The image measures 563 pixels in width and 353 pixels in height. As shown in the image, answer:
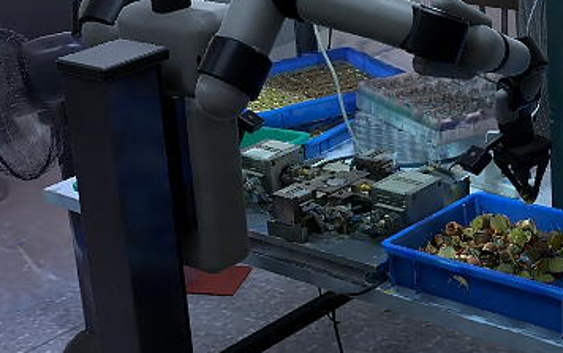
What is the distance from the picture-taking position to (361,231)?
247.8 cm

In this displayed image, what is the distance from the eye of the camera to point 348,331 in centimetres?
381.2

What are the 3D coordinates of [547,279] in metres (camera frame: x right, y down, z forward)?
(0.441, 0.170, 2.300)

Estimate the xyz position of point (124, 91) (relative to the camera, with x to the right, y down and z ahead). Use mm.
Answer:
(-225, -122, 2002)

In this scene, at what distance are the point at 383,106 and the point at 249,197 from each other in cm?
42.4

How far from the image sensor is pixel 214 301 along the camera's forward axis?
4.063 metres

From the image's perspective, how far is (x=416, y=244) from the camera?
7.917 ft

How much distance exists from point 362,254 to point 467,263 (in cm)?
20.9

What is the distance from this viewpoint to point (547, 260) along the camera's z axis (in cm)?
234.4

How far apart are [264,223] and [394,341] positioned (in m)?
1.250

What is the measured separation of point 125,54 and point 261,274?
2.242 m

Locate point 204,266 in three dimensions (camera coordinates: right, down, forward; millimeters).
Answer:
(-119, 140, 2172)

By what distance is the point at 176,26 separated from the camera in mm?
2056

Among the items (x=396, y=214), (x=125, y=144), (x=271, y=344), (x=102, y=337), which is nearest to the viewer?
(x=125, y=144)

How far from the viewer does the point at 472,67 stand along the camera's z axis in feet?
6.451

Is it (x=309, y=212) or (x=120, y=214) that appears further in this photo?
(x=309, y=212)

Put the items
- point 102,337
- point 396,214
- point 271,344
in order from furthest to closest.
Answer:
point 271,344, point 396,214, point 102,337

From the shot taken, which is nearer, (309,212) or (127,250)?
(127,250)

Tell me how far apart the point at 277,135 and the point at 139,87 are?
0.974m

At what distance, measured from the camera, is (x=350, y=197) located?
2.529m

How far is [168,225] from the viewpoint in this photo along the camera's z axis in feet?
6.947

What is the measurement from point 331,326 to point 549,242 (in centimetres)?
154.6

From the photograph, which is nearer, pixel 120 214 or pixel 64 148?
pixel 120 214
